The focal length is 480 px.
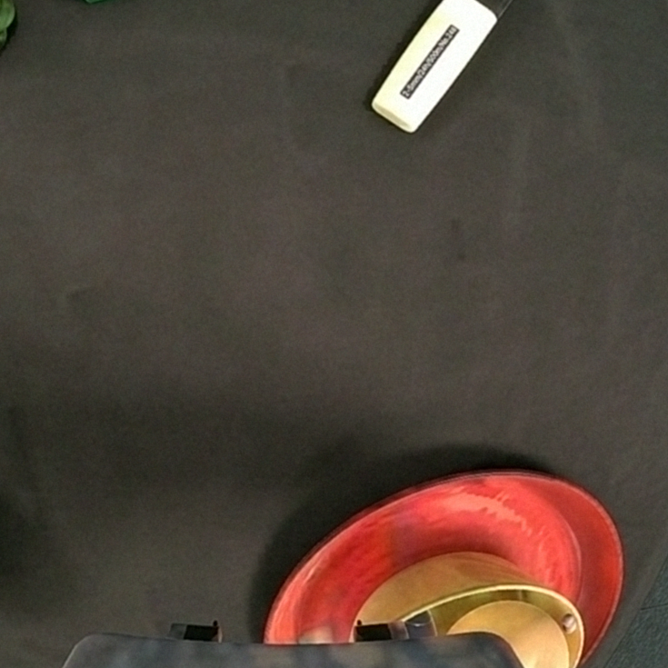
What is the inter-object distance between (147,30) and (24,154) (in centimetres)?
7.8

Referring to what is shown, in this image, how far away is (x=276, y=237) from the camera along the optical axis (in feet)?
0.612

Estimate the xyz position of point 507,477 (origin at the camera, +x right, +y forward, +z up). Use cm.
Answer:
(7.7, 19.2, -6.1)

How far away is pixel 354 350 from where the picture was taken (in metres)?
0.194

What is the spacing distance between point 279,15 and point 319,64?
1.19 inches

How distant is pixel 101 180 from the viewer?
177 mm

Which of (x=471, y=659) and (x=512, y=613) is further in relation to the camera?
(x=512, y=613)

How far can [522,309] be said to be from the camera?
198 mm

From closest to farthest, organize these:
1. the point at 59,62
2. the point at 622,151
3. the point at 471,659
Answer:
the point at 471,659
the point at 59,62
the point at 622,151

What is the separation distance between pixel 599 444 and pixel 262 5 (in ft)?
0.842

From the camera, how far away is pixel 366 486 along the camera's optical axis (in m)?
0.203

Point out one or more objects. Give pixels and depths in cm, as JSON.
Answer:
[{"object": "yellow highlighter", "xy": [419, 83], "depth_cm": 17.0}]

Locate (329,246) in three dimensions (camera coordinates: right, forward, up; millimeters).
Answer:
(-2, 189, 35)

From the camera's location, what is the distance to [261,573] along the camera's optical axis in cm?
20.5

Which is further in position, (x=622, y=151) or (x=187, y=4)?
(x=622, y=151)

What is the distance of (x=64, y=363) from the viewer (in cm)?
18.5

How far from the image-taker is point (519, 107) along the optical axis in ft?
0.612

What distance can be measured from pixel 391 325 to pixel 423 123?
87mm
